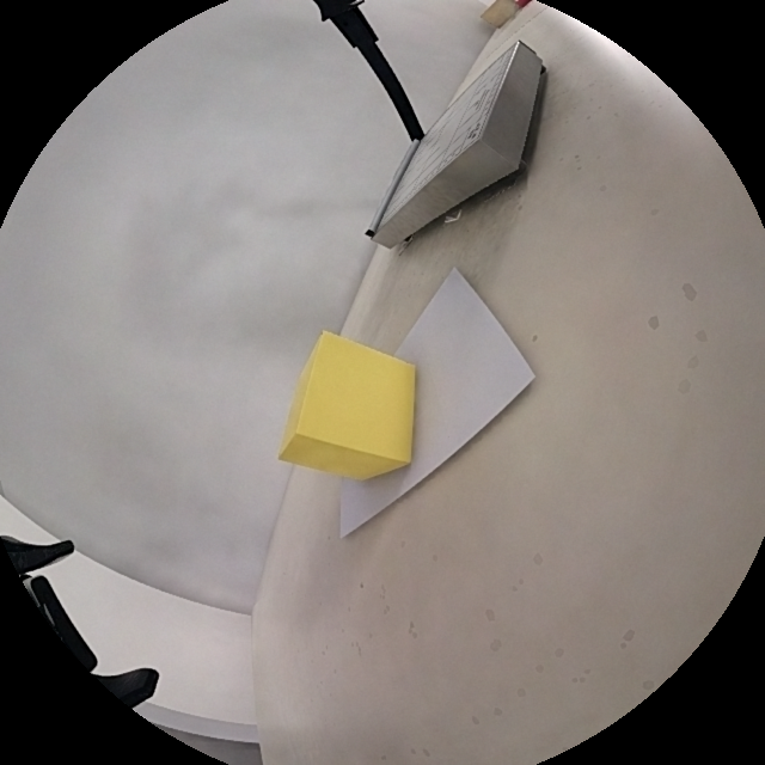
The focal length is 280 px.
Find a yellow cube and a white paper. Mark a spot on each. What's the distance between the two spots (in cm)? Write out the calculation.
Yellow cube: pixel (374, 428), depth ~ 13.6 cm
White paper: pixel (485, 369), depth ~ 11.1 cm
Difference across the image ~ 5.4 cm
Depth difference = 13.6 - 11.1 = 2.5 cm
Straight-line distance = sqrt(difference across the image**2 + depth difference**2) = sqrt(5.4**2 + 2.5**2) = 6.0 cm
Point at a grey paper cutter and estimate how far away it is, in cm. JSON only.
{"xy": [466, 129], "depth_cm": 12.6}
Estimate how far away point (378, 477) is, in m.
0.165
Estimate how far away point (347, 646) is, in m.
0.122
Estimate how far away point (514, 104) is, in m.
0.102
